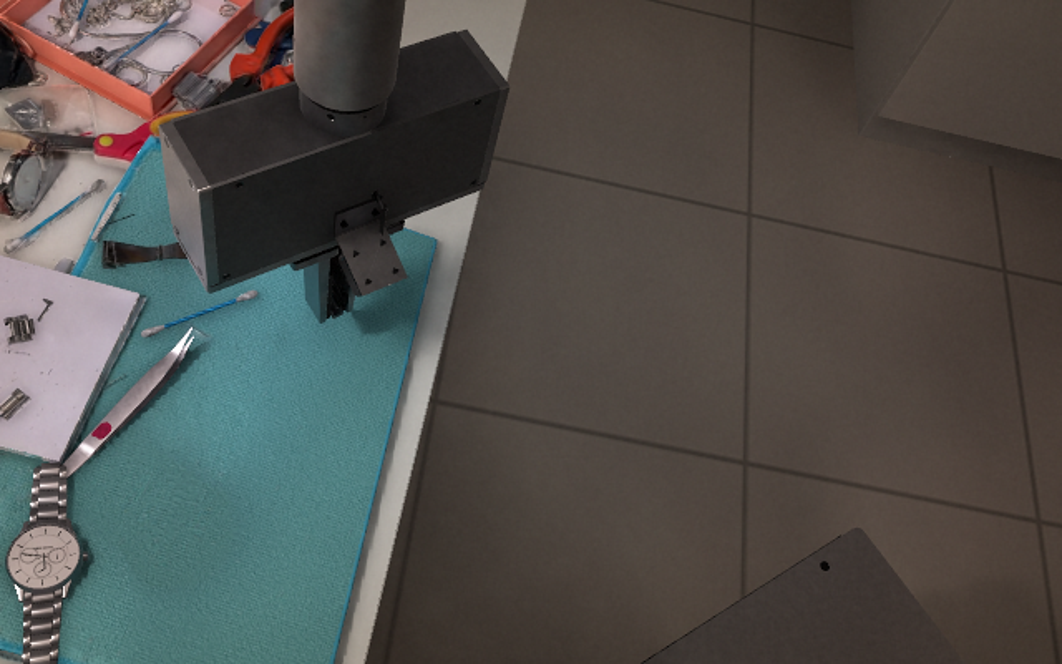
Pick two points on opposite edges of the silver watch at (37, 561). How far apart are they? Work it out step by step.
Actual size: about 4.0 cm
Endpoints: (6, 552), (79, 574)
Apparent size = sqrt((79 - 6)^2 + (574 - 552)^2) = 76 px
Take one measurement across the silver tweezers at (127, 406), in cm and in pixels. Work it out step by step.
Actual size: about 10.1 cm
Endpoints: (66, 468), (190, 343)
Apparent size = sqrt((190 - 66)^2 + (468 - 343)^2) = 176 px
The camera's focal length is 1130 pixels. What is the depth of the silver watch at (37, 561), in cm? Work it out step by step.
Distance from the camera = focal length * actual size / apparent size = 1130 * 4.0 / 76 = 59.5 cm
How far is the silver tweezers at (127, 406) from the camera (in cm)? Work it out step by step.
Distance from the camera = focal length * actual size / apparent size = 1130 * 10.1 / 176 = 64.8 cm
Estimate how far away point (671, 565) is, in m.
1.496
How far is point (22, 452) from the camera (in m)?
0.635
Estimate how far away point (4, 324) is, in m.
0.672
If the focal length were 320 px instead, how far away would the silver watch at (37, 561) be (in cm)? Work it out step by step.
Distance from the camera = focal length * actual size / apparent size = 320 * 4.0 / 76 = 16.8 cm
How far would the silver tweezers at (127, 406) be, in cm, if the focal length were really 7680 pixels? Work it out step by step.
Distance from the camera = focal length * actual size / apparent size = 7680 * 10.1 / 176 = 440.7 cm
